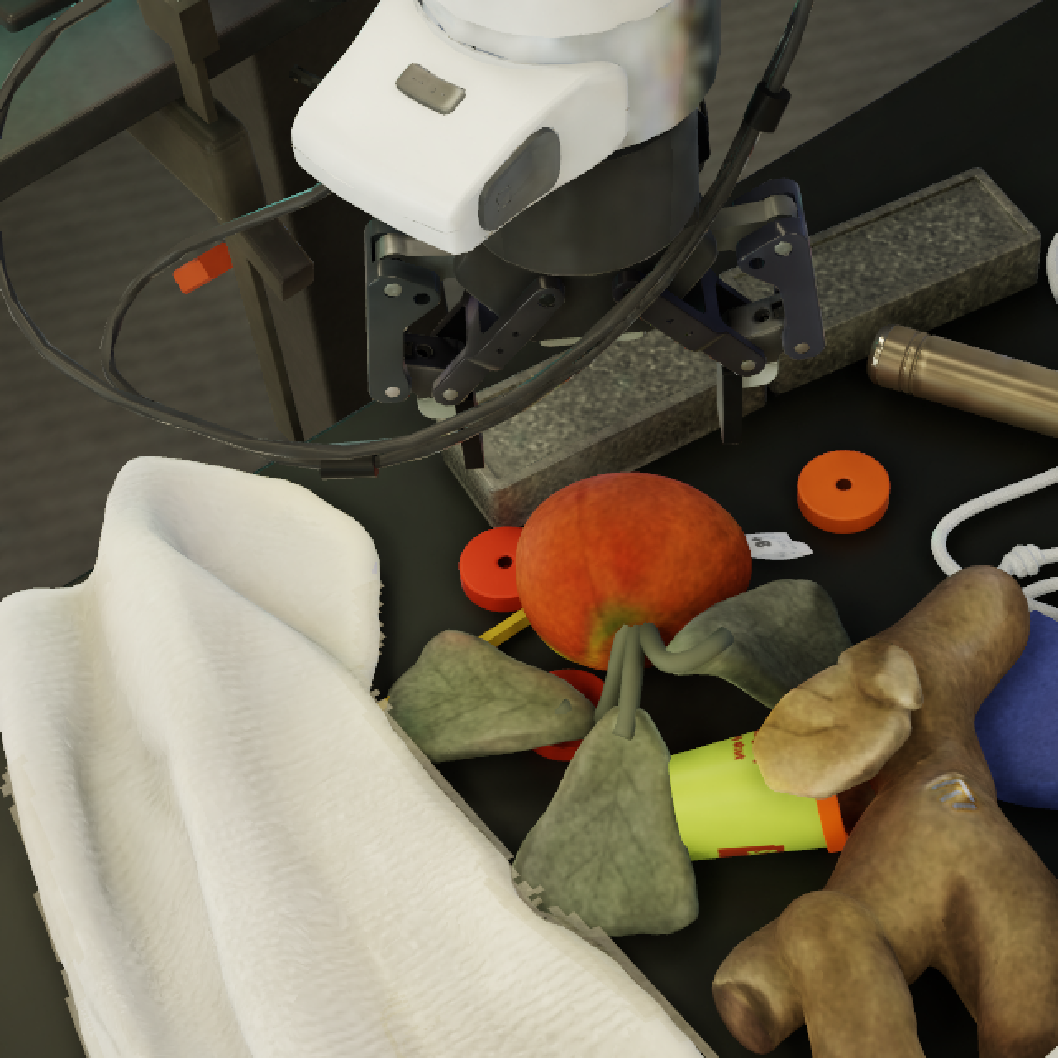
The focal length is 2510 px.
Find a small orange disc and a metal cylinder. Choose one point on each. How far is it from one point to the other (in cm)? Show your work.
Small orange disc: at (858, 501), depth ≈ 96.6 cm
Metal cylinder: at (1012, 389), depth ≈ 97.9 cm
Difference in the image plane ≈ 7.6 cm
Depth difference = 97.9 − 96.6 = 1.3 cm
Total distance = √(difference in the image plane² + depth difference²) = √(7.6² + 1.3²) = 7.7 cm
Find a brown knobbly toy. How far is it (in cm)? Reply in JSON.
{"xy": [910, 748], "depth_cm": 85.4}
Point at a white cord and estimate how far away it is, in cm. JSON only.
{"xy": [953, 518], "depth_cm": 95.6}
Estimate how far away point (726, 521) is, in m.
0.912
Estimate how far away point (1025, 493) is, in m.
0.968
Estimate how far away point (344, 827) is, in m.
0.868
